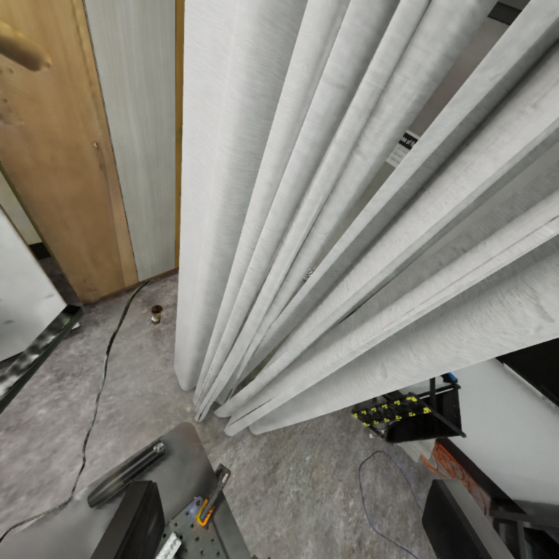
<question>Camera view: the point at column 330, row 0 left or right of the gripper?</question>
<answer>right</answer>
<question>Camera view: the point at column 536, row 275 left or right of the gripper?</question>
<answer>right</answer>
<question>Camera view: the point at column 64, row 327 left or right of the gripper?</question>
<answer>left</answer>
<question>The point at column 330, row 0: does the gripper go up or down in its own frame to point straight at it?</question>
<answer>up</answer>
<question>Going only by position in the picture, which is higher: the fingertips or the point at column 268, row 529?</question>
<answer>the fingertips</answer>
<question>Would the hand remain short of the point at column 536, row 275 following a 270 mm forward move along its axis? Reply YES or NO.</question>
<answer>NO</answer>
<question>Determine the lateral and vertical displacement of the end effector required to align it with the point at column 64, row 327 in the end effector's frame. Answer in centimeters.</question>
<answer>left by 33.8, down by 7.0</answer>
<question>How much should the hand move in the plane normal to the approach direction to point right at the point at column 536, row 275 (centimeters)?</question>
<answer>right by 28.8, up by 2.8</answer>
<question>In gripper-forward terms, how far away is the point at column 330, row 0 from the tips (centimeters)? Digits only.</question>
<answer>20.0</answer>
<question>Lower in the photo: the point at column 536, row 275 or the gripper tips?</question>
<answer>the gripper tips</answer>
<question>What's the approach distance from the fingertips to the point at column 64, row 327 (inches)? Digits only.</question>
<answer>9.3</answer>
